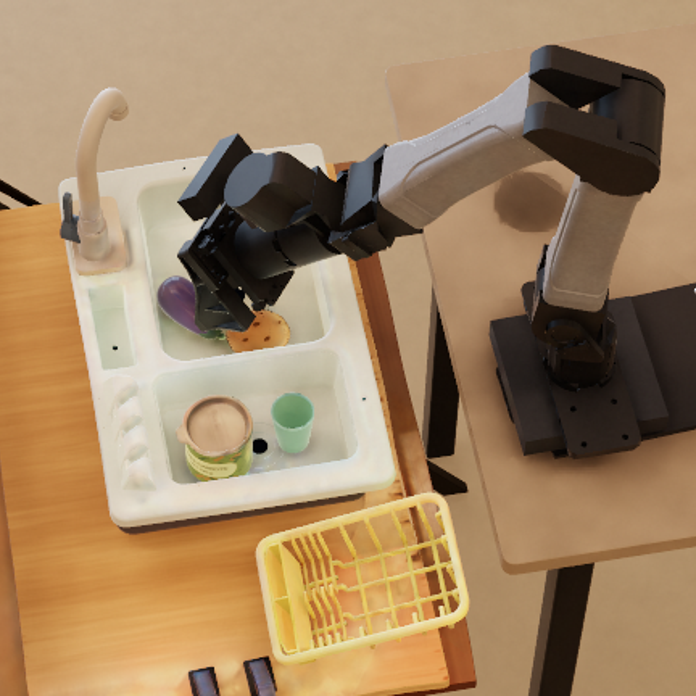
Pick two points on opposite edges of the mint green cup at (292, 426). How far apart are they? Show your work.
True size ≈ 5.7 cm
Edge pixels: (292, 393), (292, 452)
Apparent size = 452 - 393 = 59 px
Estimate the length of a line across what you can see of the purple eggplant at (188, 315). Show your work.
True size ≈ 6.5 cm
Edge pixels: (166, 278), (201, 336)
Apparent size = sqrt((201 - 166)^2 + (336 - 278)^2) = 68 px
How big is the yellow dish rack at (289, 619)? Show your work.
True size ≈ 18.2 cm
Edge pixels: (264, 605), (459, 555)
Apparent size = sqrt((459 - 264)^2 + (605 - 555)^2) = 201 px
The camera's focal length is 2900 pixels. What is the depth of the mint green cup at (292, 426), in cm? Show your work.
Distance from the camera = focal length * true size / apparent size = 2900 * 5.7 / 59 = 280.2 cm
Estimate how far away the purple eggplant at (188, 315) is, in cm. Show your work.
Distance from the camera = focal length * true size / apparent size = 2900 * 6.5 / 68 = 277.2 cm
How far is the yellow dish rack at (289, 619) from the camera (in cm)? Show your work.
Distance from the camera = focal length * true size / apparent size = 2900 * 18.2 / 201 = 262.6 cm
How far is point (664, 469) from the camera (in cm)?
276.4
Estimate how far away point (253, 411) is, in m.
2.75
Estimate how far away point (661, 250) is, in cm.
290.0
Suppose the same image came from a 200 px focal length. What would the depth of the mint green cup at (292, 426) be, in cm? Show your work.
Distance from the camera = focal length * true size / apparent size = 200 * 5.7 / 59 = 19.3 cm
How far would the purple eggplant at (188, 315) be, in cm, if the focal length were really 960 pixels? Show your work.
Distance from the camera = focal length * true size / apparent size = 960 * 6.5 / 68 = 91.8 cm
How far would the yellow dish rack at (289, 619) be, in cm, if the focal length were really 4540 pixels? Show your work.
Distance from the camera = focal length * true size / apparent size = 4540 * 18.2 / 201 = 411.1 cm
